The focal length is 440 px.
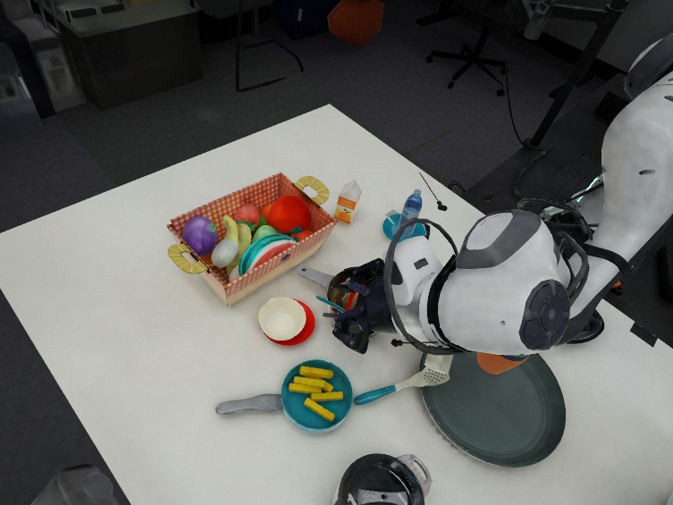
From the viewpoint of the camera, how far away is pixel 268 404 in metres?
0.674

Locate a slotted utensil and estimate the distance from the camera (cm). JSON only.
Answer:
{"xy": [369, 398], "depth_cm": 71.0}

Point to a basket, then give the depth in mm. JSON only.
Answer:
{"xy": [273, 193], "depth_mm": 918}

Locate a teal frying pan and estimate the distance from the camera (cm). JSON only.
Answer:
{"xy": [312, 425], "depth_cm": 68.0}

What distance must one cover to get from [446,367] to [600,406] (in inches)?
15.60

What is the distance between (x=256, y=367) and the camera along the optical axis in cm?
73.1

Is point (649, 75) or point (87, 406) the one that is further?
point (87, 406)

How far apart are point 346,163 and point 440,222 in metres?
0.284

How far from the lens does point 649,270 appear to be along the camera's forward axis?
108.9 centimetres

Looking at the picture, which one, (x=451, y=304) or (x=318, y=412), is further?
(x=318, y=412)

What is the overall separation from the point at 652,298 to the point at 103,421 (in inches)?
45.92

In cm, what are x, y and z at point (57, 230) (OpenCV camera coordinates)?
(-54.3, -4.3, 85.1)

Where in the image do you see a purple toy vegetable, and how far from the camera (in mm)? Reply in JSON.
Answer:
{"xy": [204, 236], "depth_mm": 757}

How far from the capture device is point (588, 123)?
58.85 inches

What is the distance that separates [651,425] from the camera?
2.531 feet

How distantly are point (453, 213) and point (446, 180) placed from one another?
56.01 inches

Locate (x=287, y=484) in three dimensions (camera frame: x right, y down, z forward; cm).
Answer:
(-7.0, 33.3, 62.5)

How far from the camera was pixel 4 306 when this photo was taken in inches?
61.35

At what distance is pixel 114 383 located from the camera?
0.680 meters

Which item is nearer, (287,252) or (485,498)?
(485,498)

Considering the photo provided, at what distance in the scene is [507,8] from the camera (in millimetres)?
1033
